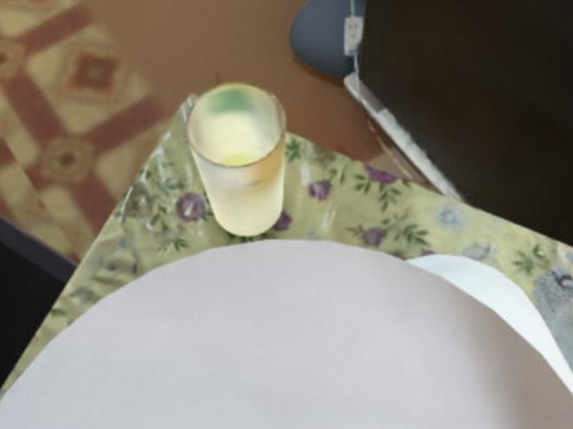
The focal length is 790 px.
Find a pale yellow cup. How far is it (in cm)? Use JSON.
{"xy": [233, 119], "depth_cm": 58.1}
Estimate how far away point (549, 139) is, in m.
1.070
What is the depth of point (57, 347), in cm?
12.0
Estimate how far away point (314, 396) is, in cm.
11.5
